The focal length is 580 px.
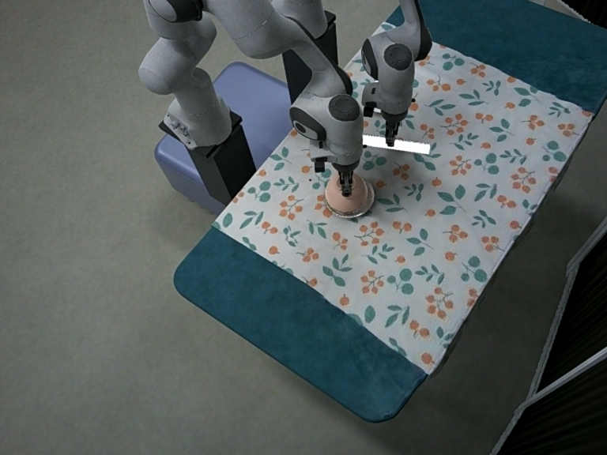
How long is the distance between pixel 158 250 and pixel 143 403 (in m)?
0.63

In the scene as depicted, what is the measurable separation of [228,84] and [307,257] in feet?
3.58

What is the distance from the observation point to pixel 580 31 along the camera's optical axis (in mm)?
1825

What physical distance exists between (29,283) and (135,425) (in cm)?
79.5

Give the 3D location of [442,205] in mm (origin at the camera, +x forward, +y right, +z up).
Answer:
(1604, 389, 61)

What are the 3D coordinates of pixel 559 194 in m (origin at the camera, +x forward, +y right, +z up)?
(2.383, 1.059, 0.136)

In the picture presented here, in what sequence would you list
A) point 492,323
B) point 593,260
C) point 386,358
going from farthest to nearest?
point 492,323 → point 593,260 → point 386,358

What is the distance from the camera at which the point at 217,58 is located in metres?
2.89

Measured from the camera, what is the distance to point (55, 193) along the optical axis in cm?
263.4

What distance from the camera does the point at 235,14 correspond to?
1136mm

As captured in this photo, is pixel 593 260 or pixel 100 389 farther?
pixel 100 389

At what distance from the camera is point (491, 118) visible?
1713 mm

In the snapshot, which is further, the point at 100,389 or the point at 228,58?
the point at 228,58

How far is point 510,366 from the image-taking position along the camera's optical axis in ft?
6.90

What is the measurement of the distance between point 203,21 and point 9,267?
63.39 inches

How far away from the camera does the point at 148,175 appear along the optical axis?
262.6cm

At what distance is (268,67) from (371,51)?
58.03 inches

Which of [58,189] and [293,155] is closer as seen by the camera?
[293,155]

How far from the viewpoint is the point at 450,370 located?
83.37 inches

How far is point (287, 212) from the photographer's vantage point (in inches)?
64.70

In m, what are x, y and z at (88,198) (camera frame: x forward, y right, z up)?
(2.603, -0.975, 0.131)

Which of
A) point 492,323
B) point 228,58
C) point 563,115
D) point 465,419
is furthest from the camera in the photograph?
point 228,58

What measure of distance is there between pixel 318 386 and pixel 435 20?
4.097 feet
